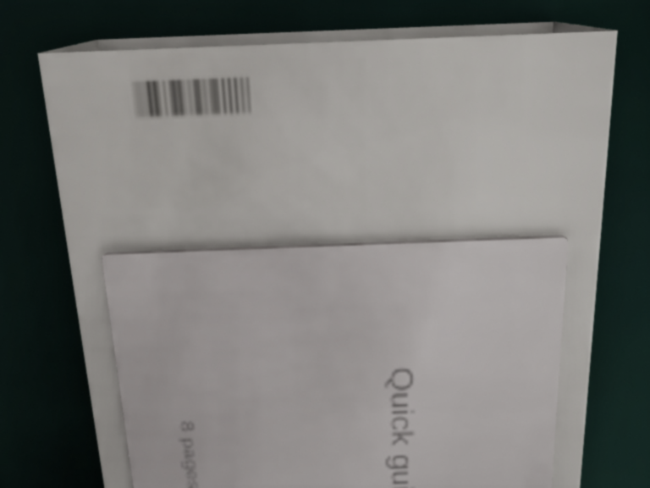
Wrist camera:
The camera sees the point at [236, 341] at a depth of 0.143 metres.
In camera coordinates, the point at [19, 230] has a depth of 0.176 metres.
The point at [398, 10] appears at a camera distance of 0.161 metres.
Going straight from the point at [150, 167] to the point at [236, 341] covers 0.036 metres.
Along the camera's viewing axis, the point at [641, 299] is 0.183 metres out.
The distance from the camera to the point at [493, 445] comes out to 0.150 metres.
